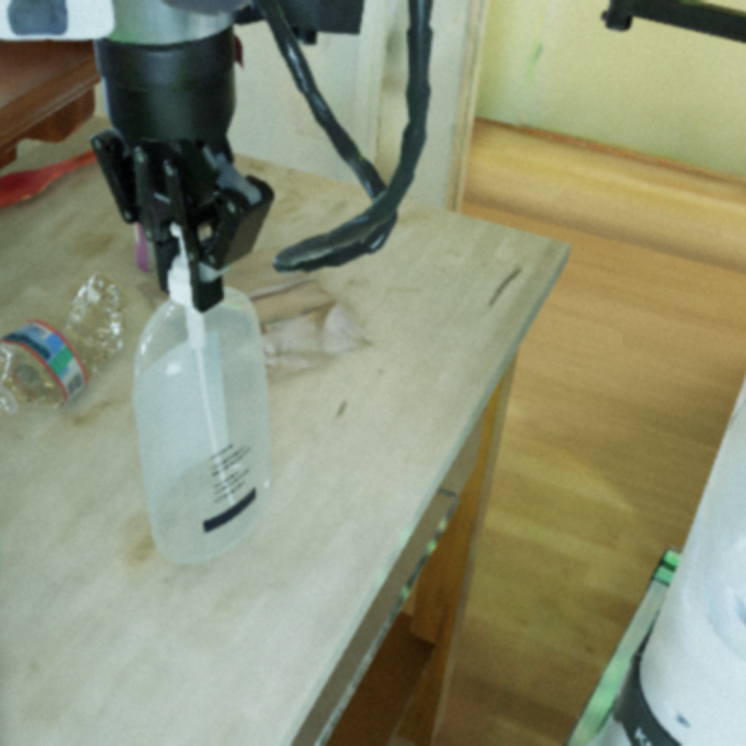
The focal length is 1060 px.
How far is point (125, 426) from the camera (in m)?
0.924
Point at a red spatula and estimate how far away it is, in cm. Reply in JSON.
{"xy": [13, 183], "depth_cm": 122.7}
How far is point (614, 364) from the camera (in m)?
2.443
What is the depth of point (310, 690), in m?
0.723
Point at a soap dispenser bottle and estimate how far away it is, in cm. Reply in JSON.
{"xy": [215, 428], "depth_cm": 70.4}
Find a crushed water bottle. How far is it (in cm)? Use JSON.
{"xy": [75, 353], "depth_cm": 94.5}
